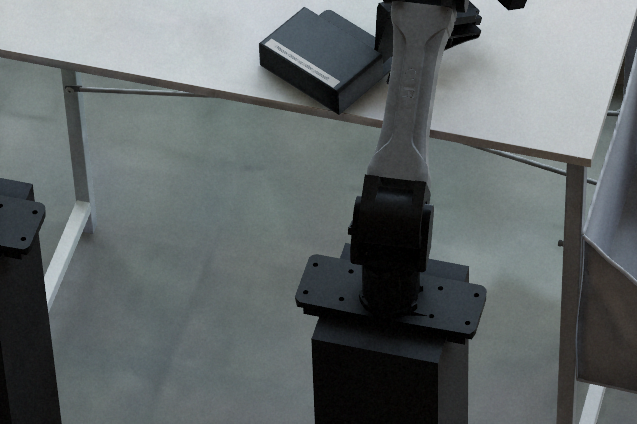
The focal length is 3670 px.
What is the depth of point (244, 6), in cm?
438.3
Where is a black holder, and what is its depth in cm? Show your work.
Pixel: (324, 75)
Opposite edges: (279, 27), (372, 86)
Span in pixels = sqrt((372 - 279)**2 + (86 - 27)**2) = 110 px
True span ~ 13.1 cm
Distance from the camera = focal length * true span / span in pixels = 3670 * 13.1 / 110 = 437.1 cm
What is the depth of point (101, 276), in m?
5.079
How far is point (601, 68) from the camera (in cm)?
432.0
